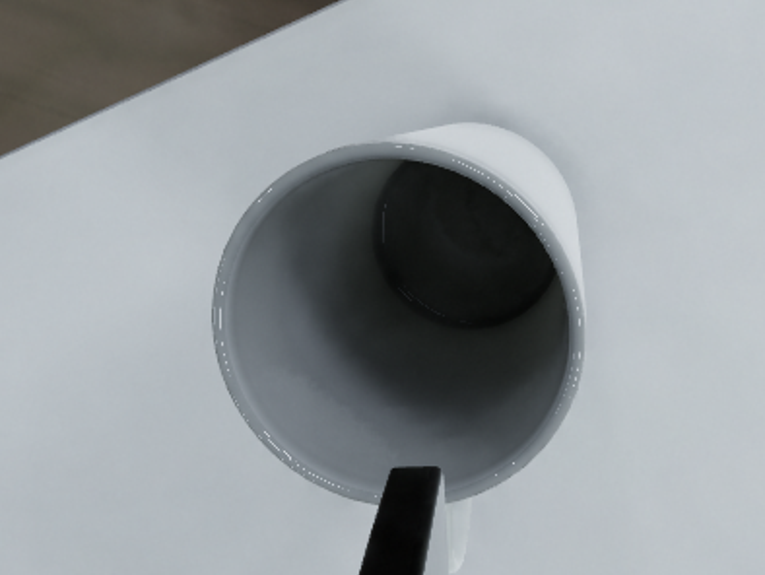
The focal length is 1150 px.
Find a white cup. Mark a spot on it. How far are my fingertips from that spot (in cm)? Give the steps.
Where the fingertips would meet: pixel (742, 484), depth ≈ 17.0 cm
White cup: pixel (397, 237), depth ≈ 36.8 cm
Ahead = object depth - fingertip depth = 36.8 - 17.0 = 19.8 cm
Right of the fingertips ≈ -7.3 cm
Down from the fingertips ≈ -5.6 cm
Distance = √(ahead² + right² + down²) = √(19.8² + (-7.3)² + (-5.6)²) = 21.8 cm
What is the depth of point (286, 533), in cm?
41.7
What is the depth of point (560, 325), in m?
0.301
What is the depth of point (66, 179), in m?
0.386
